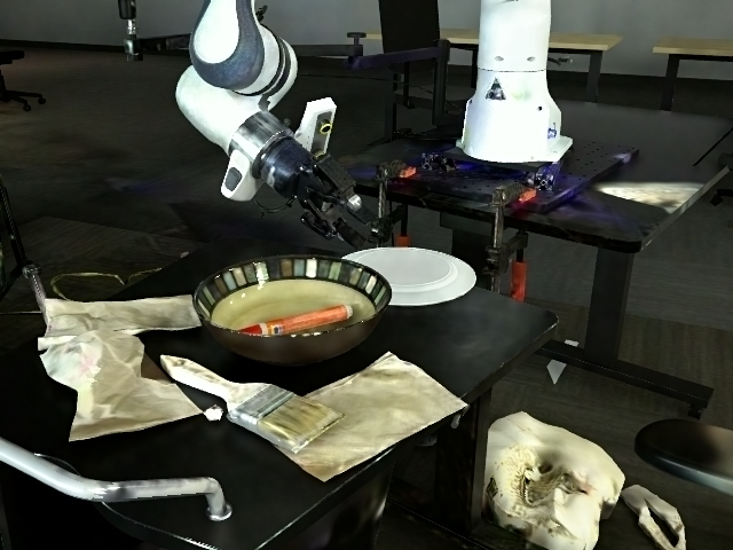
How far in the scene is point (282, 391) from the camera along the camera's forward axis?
643 millimetres

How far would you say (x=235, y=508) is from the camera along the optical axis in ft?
1.731

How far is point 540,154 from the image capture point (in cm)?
117.2

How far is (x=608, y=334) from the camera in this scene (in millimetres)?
1965

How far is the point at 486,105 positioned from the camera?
3.822 feet

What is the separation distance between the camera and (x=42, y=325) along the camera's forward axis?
2361mm

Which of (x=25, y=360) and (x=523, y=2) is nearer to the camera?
(x=25, y=360)

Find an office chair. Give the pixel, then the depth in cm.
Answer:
(714, 452), 74.6 cm

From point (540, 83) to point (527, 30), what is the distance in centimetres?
8.8

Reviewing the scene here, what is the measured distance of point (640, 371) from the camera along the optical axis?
1.975m

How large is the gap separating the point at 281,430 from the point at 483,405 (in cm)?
76.9

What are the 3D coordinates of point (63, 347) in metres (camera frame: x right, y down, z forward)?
(-0.288, 0.069, 0.686)

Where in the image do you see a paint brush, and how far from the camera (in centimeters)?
[280,418], 60.7 centimeters

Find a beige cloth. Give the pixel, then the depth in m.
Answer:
[142, 392], 0.656 m

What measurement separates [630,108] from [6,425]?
168.2cm

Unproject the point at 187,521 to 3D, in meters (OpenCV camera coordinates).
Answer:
(-0.128, 0.176, 0.514)

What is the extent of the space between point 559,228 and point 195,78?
0.558 metres

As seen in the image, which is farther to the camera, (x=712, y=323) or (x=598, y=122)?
(x=712, y=323)

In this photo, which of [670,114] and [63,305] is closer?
[63,305]

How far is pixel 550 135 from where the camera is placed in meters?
1.194
